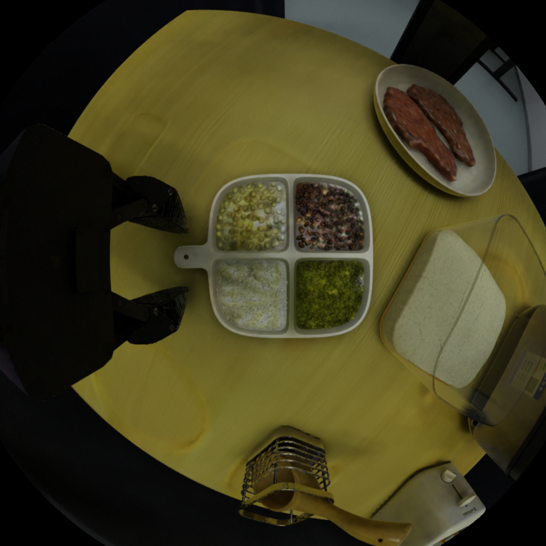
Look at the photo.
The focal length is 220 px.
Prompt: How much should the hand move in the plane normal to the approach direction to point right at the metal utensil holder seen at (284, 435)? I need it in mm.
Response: 97 to the right; 210 down

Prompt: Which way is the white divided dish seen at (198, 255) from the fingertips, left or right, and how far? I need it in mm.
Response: 9 to the right

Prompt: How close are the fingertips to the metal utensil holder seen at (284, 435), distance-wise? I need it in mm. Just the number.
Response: 231

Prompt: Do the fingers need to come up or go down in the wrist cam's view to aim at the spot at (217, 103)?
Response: up

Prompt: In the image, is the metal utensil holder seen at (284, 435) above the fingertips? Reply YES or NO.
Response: NO

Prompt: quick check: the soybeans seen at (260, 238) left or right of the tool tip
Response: right

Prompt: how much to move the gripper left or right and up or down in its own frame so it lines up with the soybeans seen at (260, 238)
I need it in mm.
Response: 69 to the right; 20 up

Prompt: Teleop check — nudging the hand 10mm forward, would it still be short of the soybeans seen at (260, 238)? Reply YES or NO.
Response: YES

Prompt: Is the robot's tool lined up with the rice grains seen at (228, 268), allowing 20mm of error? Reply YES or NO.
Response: NO

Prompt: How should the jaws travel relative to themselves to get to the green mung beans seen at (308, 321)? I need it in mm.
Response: 117 to the right; 62 down; 23 forward

